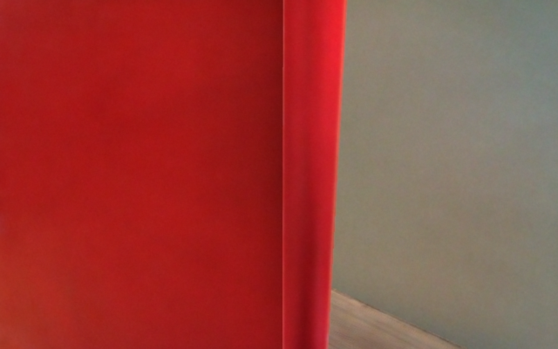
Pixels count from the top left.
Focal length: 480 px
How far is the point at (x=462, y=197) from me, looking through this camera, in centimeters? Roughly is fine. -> 49 cm
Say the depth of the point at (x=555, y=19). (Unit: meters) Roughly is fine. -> 0.42 m
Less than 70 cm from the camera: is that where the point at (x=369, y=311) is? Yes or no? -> Yes
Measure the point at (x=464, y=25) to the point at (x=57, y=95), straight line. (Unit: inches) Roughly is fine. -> 17 in
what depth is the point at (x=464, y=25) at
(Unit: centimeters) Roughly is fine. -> 46 cm
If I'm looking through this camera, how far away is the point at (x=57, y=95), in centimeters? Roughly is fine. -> 13 cm
